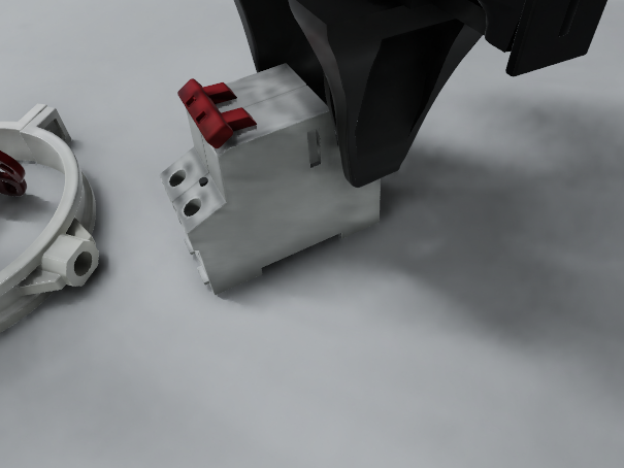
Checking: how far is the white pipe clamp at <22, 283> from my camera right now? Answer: It's 198 millimetres away.
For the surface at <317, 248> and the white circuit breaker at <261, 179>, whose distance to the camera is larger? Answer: Probably the surface at <317, 248>.
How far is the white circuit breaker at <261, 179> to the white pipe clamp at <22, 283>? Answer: Around 101 millimetres.
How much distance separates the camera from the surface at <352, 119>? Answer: It's roughly 150 millimetres from the lens.
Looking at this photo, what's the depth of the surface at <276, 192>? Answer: Roughly 182 millimetres from the viewpoint.
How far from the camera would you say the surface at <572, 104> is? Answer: Close to 264 millimetres.
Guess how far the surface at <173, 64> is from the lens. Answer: That's 319 millimetres.
